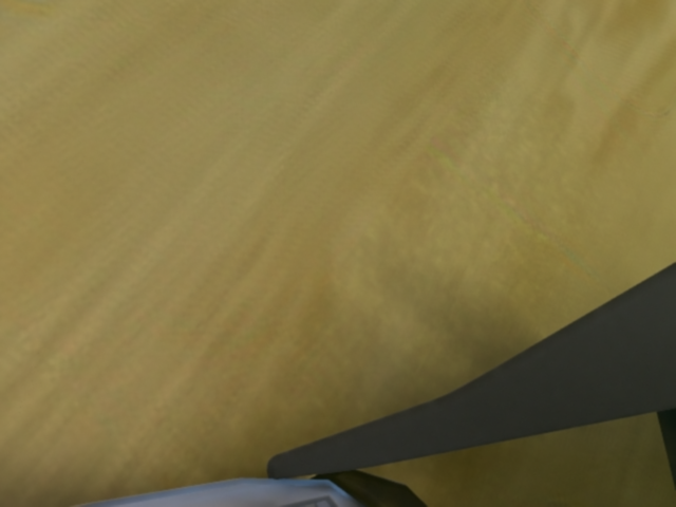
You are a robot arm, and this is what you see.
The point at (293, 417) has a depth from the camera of eighteen centimetres.
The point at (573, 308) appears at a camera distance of twenty-five centimetres.
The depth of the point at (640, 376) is nine centimetres.
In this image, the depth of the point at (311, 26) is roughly twenty-three centimetres.
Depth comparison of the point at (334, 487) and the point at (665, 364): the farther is the point at (334, 487).
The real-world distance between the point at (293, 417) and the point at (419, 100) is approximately eleven centimetres.
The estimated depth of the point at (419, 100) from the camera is twenty-four centimetres.
